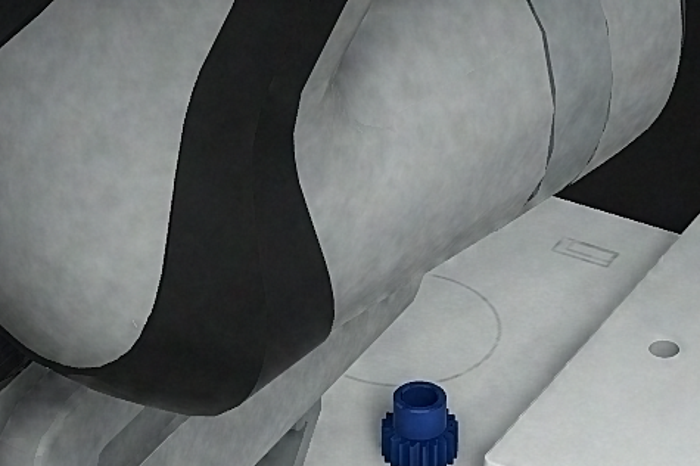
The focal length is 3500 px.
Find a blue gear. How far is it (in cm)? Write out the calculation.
Pixel: (422, 434)
Edges: (381, 428), (457, 428)
Span in the image = 457 - 381 = 76 px
Actual span ≈ 2.2 cm
Depth = focal length × actual span / span in the image = 3500 × 2.2 / 76 = 101.3 cm
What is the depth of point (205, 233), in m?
0.690
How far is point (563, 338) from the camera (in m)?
1.085
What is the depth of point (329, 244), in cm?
71.2
